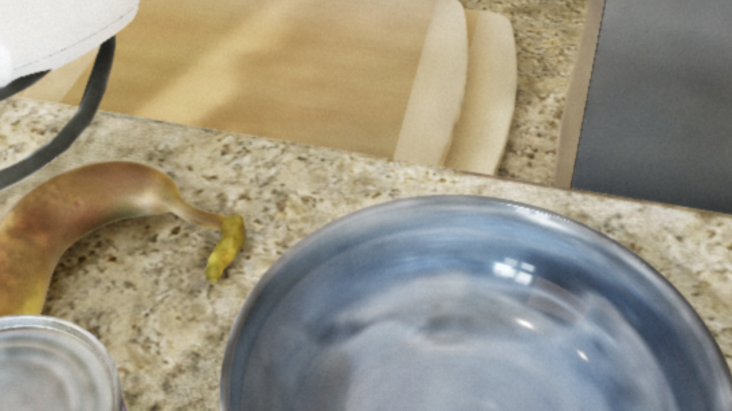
What depth would a depth sensor at the camera report for the spot at x=633, y=70 in centimeters?
Answer: 49.0 centimeters
Is the spot at x=619, y=169 located more distant from the camera compared to the spot at x=216, y=296?
Answer: yep
Which is farther out, the spot at x=125, y=226 or the spot at x=35, y=290?
Answer: the spot at x=125, y=226
Which one's nearer, the spot at x=366, y=356 or the spot at x=2, y=203?
Answer: the spot at x=366, y=356
Between the spot at x=2, y=203 and the spot at x=366, y=356, how far is it in centimeters?
Answer: 23.4 centimeters
